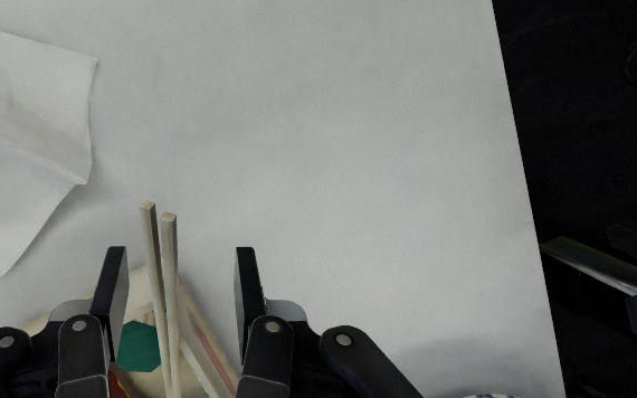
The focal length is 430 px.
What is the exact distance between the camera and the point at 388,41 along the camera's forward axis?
272 mm

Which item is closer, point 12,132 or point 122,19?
point 12,132

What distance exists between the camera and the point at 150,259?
0.169 m

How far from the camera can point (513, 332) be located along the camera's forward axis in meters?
0.346

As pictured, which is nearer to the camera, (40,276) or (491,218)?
(40,276)

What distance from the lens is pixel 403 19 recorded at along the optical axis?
0.893ft

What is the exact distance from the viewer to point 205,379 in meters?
0.219

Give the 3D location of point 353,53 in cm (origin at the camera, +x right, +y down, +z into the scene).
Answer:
(1.2, -8.6, 26.8)

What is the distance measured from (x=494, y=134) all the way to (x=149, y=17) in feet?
0.723

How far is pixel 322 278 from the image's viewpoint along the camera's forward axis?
0.972ft

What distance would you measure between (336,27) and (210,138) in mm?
97

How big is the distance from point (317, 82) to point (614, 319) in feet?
1.246

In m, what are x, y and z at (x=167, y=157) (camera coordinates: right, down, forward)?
(-0.097, -0.026, 0.247)

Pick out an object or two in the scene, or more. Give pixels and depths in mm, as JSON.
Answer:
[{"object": "chopstick", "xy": [157, 286], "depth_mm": 179}]

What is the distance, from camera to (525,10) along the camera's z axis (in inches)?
44.27

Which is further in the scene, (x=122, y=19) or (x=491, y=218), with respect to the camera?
(x=491, y=218)

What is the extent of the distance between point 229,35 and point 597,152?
121.3cm

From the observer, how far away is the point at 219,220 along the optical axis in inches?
10.48
